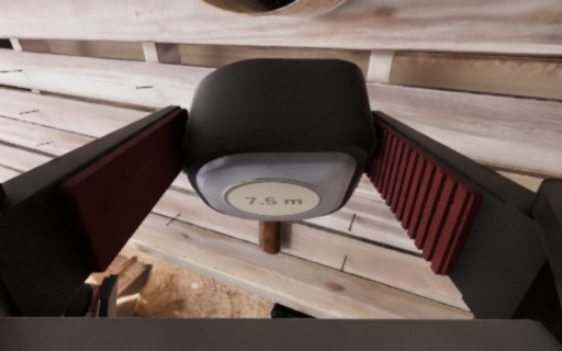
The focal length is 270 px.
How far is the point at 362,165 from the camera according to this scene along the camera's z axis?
97 millimetres

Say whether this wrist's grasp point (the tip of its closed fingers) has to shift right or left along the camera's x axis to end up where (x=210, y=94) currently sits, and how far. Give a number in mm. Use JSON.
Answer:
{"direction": "left", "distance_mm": 23}

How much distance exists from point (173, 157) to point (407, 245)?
0.354 meters

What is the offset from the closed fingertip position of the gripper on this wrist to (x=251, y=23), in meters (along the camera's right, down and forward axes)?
(-0.031, -0.156, 0.189)

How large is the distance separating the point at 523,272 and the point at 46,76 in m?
0.690

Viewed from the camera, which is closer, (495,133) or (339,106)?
(339,106)

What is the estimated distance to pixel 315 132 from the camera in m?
0.085

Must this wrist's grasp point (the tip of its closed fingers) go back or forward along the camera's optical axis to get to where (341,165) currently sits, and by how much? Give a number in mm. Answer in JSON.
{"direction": "back", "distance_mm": 32}

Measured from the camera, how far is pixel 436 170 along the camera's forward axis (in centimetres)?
6.2

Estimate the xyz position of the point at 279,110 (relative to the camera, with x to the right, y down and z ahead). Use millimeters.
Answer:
(-1, -22, 88)

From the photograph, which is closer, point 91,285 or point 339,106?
point 339,106

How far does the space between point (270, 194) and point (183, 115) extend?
0.047 meters

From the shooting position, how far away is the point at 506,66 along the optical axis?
1.061 ft

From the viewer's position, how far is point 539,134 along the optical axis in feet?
0.834

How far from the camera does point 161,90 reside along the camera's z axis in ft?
1.341

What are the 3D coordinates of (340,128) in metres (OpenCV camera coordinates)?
(0.019, -0.015, 0.085)

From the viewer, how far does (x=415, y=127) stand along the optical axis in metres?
0.294

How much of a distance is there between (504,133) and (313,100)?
273 mm

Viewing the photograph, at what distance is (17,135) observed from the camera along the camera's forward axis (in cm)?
64.5

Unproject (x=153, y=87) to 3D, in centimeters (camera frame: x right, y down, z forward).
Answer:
(-19.6, -13.5, 41.1)

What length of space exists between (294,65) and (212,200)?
0.064 meters

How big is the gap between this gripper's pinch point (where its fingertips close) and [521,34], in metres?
0.254

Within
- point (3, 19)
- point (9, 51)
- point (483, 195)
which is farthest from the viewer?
point (9, 51)

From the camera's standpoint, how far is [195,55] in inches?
18.96

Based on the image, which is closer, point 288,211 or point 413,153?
point 413,153

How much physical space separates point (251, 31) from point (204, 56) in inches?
7.63

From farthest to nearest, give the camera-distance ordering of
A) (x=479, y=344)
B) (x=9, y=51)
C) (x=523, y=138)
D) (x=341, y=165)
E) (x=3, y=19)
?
1. (x=9, y=51)
2. (x=3, y=19)
3. (x=523, y=138)
4. (x=341, y=165)
5. (x=479, y=344)
